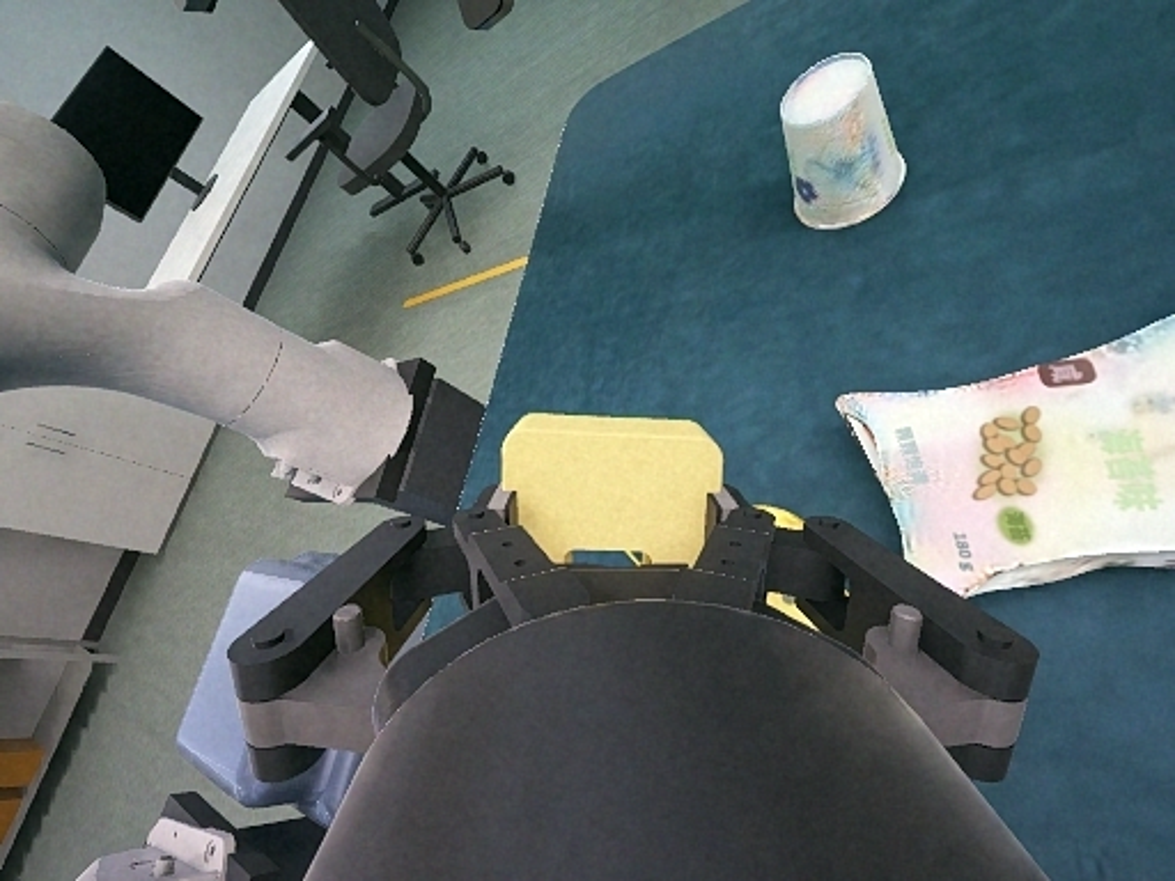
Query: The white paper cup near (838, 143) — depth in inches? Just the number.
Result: 12.5
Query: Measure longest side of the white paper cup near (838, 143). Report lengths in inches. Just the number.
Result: 4.0
